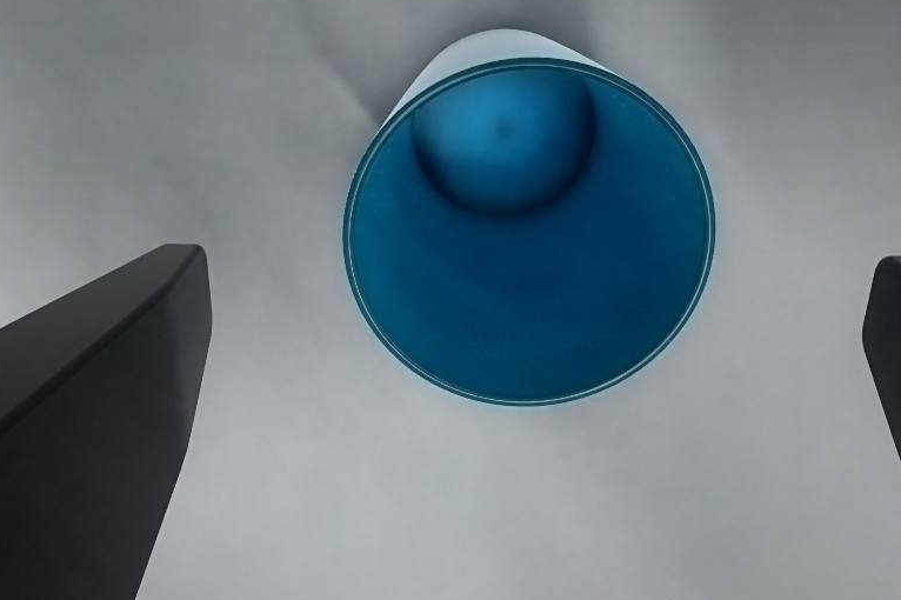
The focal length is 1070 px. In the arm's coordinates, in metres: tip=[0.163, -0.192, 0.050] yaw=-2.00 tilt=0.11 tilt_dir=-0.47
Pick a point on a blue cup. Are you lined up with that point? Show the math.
Blue cup: at (569, 207)
Spot straight below the gripper: (503, 148)
Offset right in the picture ≈ 0.010 m
Offset up in the picture ≈ -0.008 m
Picture right, in the arm's axes = (cos(yaw), sin(yaw)) = (cos(-2.00), sin(-2.00)) = (-0.416, -0.909)
Picture up, in the arm's axes = (-sin(yaw), cos(yaw)) = (0.909, -0.416)
Move = offset right × picture right + offset up × picture up = 0.010 × (-0.416, -0.909) + (-0.008) × (0.909, -0.416) = (-0.011, -0.006) m
Target = tip + move = (0.163, -0.192) + (-0.011, -0.006) = (0.152, -0.198) m
Distance to move = √((-0.011)² + (-0.006)²) = 0.013 m
Lined up (within 0.02 m)? 0.013 < 0.02, so yes
